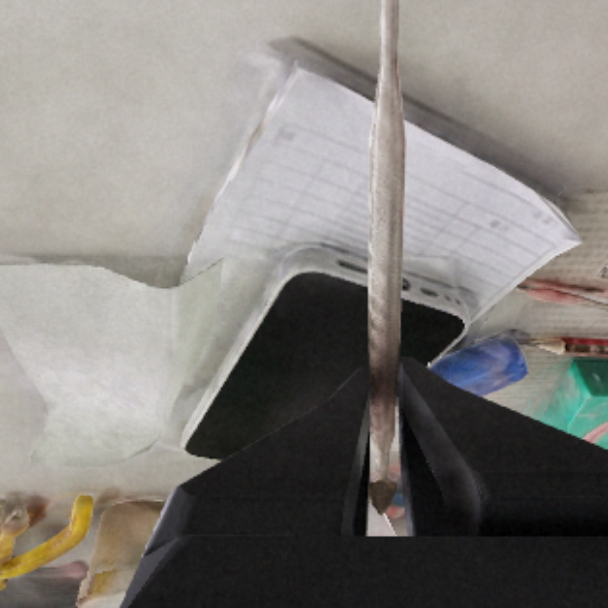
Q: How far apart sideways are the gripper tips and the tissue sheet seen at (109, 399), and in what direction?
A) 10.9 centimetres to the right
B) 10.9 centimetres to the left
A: B) 10.9 centimetres to the left
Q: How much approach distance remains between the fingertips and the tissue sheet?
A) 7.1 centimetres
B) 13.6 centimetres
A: A) 7.1 centimetres
